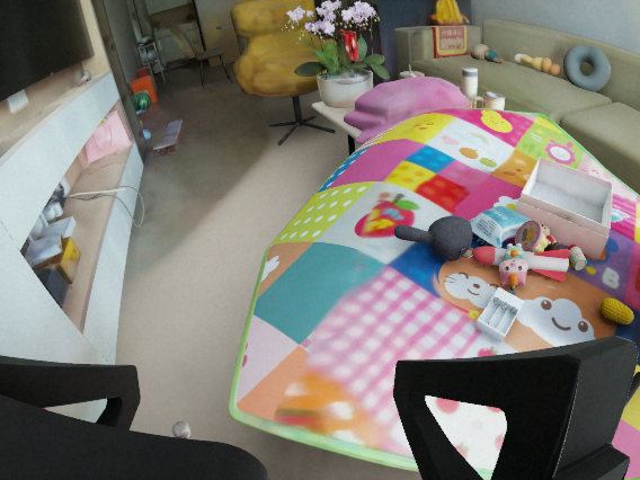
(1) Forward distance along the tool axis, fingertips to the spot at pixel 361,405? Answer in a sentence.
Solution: The spot at pixel 361,405 lies ahead of the gripper tips, along the gripper axis, by 10.4 in.
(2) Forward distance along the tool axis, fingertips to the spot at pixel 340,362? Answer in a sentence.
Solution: The spot at pixel 340,362 lies ahead of the gripper tips, along the gripper axis, by 12.6 in.
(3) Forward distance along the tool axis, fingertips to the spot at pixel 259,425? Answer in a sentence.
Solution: The spot at pixel 259,425 lies ahead of the gripper tips, along the gripper axis, by 11.7 in.
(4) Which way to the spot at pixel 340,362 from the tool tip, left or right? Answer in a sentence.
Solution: Relative to the gripper, the spot at pixel 340,362 is on the right.
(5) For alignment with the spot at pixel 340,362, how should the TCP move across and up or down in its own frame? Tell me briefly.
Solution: Go 3.4 in to the right and 5.2 in down.
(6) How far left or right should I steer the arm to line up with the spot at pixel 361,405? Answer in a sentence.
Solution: The lateral shift required before the jaws line up with the spot at pixel 361,405 is 4.1 in to the right.
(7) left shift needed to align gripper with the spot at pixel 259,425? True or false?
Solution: true
